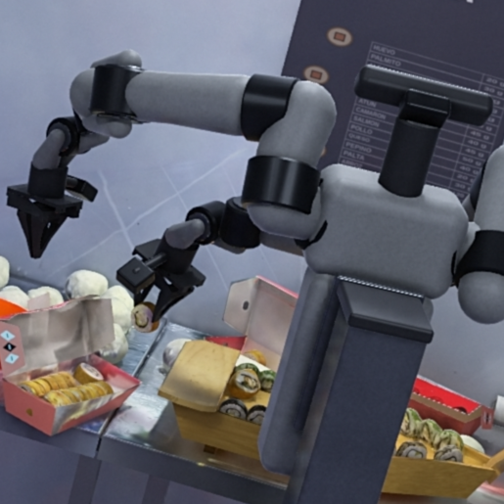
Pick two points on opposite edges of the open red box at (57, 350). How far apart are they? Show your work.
Physical size ≈ 20.5 cm
Endpoints: (37, 296), (83, 421)
Apparent size = √((83 - 37)² + (421 - 296)²) = 133 px
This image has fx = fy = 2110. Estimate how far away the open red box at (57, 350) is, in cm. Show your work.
Depth = focal length · physical size / apparent size = 2110 · 20.5 / 133 = 325.2 cm
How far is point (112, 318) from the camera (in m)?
3.225
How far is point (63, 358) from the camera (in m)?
3.191
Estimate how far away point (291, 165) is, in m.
2.668
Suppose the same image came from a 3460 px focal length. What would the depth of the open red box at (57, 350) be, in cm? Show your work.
Depth = focal length · physical size / apparent size = 3460 · 20.5 / 133 = 533.3 cm
